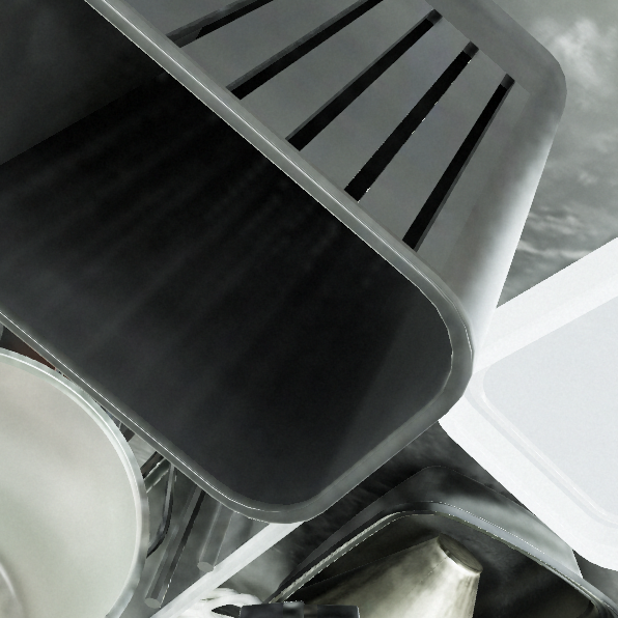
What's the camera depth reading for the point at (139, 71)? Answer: 0.197 metres.
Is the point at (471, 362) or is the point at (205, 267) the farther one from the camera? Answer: The point at (205, 267).
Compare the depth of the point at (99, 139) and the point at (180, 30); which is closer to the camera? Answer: The point at (180, 30).
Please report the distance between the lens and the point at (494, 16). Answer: 0.202 metres.
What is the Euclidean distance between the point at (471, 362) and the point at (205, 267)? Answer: 0.078 metres.
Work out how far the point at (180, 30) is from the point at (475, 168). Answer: 0.053 metres.
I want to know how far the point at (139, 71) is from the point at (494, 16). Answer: 0.082 metres.
